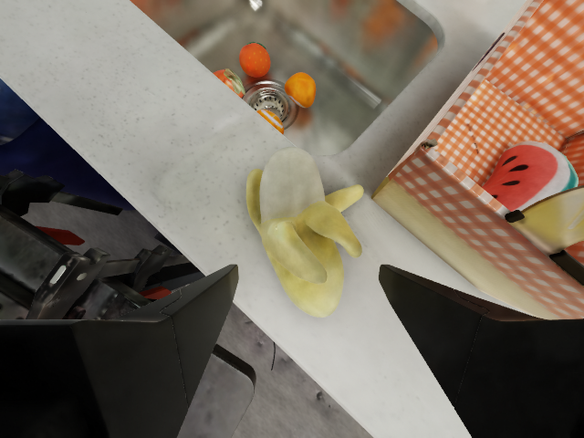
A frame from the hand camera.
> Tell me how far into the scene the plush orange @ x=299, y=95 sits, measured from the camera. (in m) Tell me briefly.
The plush orange @ x=299, y=95 sits about 0.320m away.
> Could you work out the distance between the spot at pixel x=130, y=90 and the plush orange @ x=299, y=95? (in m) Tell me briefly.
Roughly 0.239m in a straight line.
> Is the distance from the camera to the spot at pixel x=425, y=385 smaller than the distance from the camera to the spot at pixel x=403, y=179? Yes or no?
No.
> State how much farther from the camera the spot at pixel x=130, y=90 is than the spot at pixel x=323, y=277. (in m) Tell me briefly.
Roughly 0.095m farther from the camera.
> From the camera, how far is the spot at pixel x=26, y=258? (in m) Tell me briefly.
0.195m or so.
